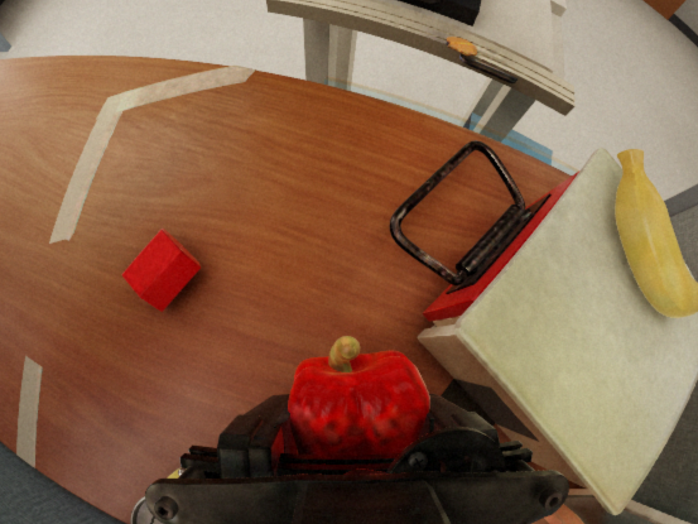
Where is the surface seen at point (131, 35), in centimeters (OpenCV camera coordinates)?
(-97.0, -103.7, 118.2)

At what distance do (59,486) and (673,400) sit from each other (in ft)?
1.484

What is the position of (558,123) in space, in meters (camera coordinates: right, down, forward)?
(0.852, -0.569, 1.208)

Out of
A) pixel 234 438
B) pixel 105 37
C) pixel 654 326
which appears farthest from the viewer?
pixel 105 37

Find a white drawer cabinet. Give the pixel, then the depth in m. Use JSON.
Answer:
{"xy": [547, 297], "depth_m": 0.145}

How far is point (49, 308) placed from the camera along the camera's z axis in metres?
0.222

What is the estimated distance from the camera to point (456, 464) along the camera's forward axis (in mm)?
78

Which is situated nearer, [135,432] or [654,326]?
[654,326]

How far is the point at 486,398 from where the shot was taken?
7.91 inches

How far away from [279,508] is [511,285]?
0.414ft

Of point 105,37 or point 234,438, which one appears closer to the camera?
point 234,438

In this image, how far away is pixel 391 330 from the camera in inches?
9.47

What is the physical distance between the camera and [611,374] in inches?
5.48

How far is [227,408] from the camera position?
0.220 meters

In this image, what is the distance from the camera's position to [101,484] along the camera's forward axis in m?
0.195

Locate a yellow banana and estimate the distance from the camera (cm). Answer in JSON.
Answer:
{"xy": [662, 278], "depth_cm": 12.8}

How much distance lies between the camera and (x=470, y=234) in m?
0.261

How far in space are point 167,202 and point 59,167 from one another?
0.452 feet

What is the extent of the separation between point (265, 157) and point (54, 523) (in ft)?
1.074
